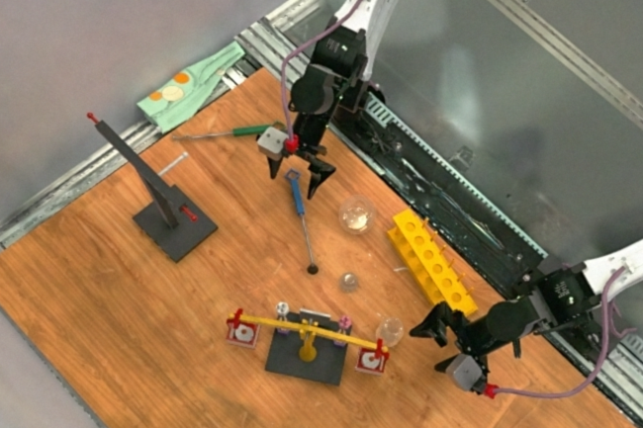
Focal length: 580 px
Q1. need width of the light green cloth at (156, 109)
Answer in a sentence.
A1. To fit around the light green cloth at (156, 109), the fingers should spread 0.083 metres.

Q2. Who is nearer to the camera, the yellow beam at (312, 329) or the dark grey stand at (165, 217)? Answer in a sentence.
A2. Between the yellow beam at (312, 329) and the dark grey stand at (165, 217), the one closer to the camera is the yellow beam.

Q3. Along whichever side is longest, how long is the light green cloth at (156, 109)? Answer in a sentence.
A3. End to end, the light green cloth at (156, 109) spans about 0.264 metres.

